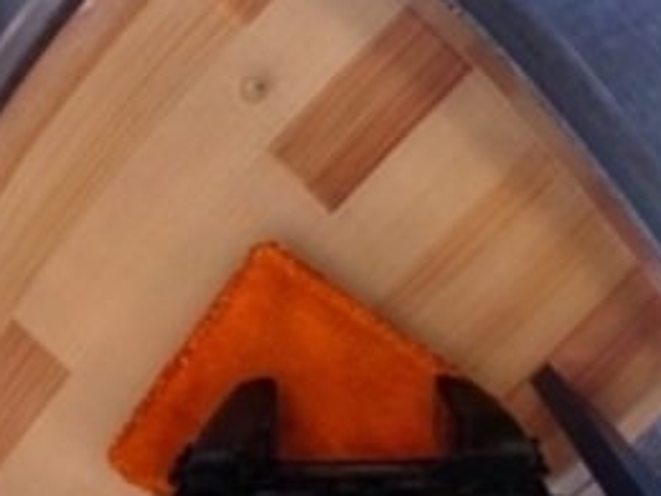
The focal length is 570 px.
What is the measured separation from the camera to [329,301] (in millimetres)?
173

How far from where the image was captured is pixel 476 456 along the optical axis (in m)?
0.122

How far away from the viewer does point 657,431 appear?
2.633 feet

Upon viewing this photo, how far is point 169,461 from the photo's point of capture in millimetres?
172

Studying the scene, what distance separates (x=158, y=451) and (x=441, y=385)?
0.307ft

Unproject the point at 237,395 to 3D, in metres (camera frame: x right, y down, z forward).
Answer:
(-0.028, 0.044, 0.163)

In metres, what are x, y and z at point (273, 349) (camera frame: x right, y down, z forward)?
(-0.018, 0.032, 0.176)

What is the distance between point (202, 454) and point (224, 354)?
0.160 feet

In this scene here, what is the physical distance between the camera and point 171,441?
6.89 inches

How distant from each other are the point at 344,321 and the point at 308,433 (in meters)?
0.042

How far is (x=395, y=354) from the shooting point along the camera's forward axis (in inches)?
7.02

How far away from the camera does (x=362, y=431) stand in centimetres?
18.2

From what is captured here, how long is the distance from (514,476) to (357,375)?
0.215 ft

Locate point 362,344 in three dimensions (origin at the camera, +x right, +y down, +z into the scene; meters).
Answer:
(0.010, 0.030, 0.176)

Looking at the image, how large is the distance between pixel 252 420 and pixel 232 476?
22 millimetres

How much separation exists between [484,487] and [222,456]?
0.066 m

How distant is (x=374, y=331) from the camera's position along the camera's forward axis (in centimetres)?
17.6

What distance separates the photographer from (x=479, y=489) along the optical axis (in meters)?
0.134
